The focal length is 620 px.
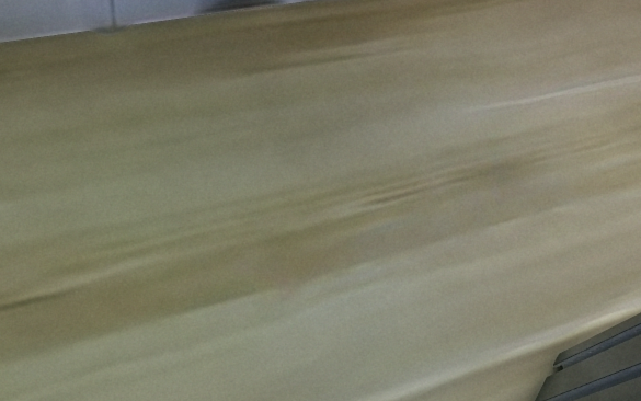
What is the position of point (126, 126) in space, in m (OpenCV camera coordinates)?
(-0.123, -0.047, 0.393)

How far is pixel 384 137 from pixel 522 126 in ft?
0.353

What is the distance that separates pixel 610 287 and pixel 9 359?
35.8 cm

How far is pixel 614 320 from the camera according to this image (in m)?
0.387

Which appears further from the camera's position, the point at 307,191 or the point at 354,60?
the point at 354,60

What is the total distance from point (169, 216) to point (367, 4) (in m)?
0.235

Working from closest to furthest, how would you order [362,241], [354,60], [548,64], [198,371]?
[198,371] < [362,241] < [354,60] < [548,64]

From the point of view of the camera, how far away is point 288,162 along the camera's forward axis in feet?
1.314

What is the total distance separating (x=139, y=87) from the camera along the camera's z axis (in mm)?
409

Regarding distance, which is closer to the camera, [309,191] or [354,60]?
[309,191]

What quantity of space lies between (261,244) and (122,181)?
9.3cm

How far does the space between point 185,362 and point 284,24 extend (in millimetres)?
255

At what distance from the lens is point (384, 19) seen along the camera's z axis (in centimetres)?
47.7

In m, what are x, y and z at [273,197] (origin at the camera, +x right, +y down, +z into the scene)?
(-0.030, -0.002, 0.386)

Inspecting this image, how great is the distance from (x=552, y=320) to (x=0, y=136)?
1.167ft

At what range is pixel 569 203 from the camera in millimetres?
424

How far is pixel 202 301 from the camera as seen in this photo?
0.347 metres

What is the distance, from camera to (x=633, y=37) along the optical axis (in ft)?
1.699

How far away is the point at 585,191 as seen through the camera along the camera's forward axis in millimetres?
431

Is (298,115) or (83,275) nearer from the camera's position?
(83,275)

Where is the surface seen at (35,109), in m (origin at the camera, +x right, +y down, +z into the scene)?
(-0.179, -0.057, 0.387)

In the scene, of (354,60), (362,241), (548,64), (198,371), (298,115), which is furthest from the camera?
(548,64)

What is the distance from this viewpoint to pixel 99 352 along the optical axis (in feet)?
1.067
